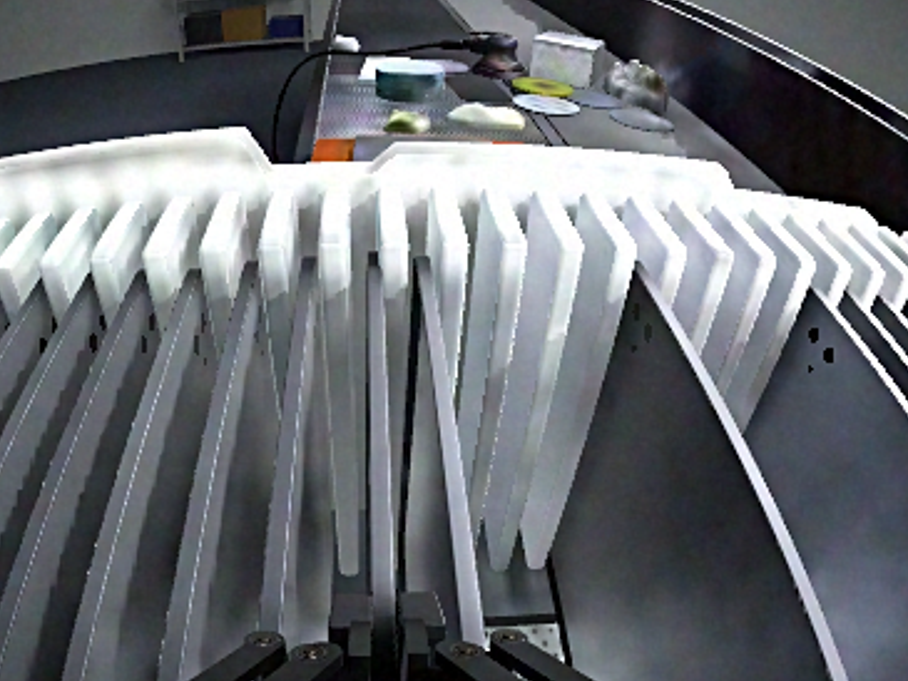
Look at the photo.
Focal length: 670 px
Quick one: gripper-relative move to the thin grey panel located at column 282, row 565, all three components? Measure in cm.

The arm brings its fingertips to the thin grey panel located at column 282, row 565 by translating the gripper 2.4 centimeters left, 0.8 centimeters up and 0.9 centimeters forward.

